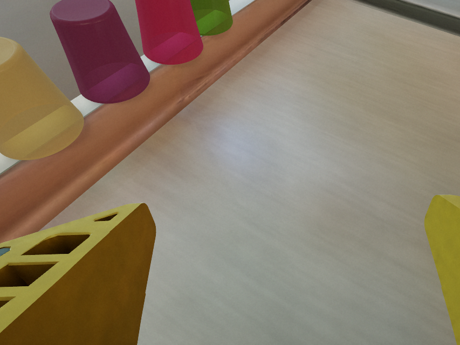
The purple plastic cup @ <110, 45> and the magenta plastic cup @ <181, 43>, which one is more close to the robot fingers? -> the purple plastic cup
